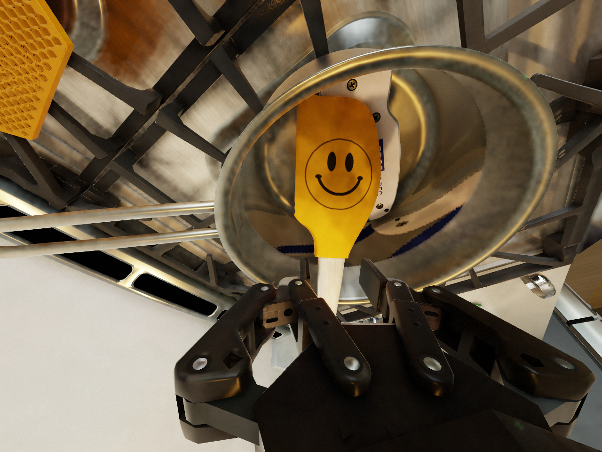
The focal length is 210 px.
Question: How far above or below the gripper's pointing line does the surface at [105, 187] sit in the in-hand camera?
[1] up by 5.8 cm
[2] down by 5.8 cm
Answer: [1]

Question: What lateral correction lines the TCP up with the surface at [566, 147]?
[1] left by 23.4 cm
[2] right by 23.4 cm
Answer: [2]

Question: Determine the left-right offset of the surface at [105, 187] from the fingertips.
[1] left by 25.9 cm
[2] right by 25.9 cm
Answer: [1]

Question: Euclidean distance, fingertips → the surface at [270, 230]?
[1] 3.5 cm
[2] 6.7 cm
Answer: [2]

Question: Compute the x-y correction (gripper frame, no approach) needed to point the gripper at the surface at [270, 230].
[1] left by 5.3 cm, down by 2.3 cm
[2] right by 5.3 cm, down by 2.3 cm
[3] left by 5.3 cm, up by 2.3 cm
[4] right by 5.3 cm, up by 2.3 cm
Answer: [3]

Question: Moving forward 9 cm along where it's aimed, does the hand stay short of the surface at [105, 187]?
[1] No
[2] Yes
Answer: [2]

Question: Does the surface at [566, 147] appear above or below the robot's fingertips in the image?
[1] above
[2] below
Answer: [1]

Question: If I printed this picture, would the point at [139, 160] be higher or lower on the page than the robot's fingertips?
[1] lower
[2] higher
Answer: [2]

